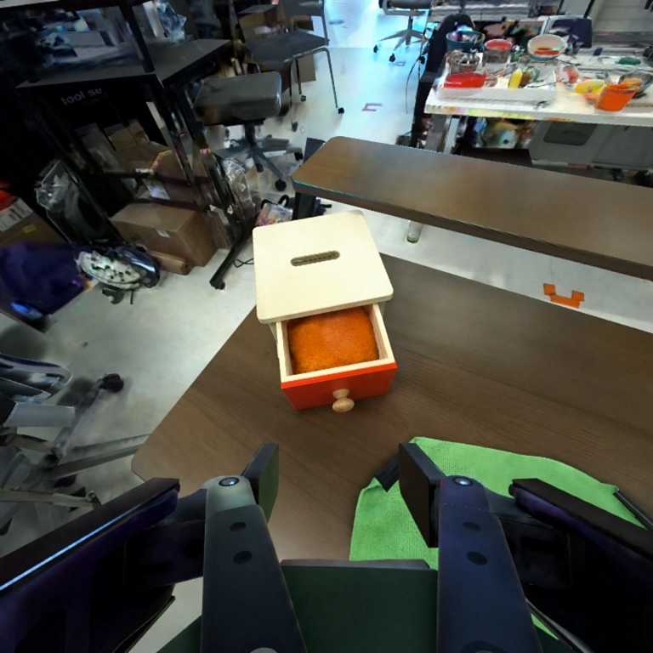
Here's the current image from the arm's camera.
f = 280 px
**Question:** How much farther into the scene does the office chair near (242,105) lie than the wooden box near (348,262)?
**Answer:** approximately 46in

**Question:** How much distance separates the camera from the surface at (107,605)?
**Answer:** approximately 3in

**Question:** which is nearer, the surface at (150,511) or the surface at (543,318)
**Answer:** the surface at (150,511)

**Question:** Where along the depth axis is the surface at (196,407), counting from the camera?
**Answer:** approximately 14in

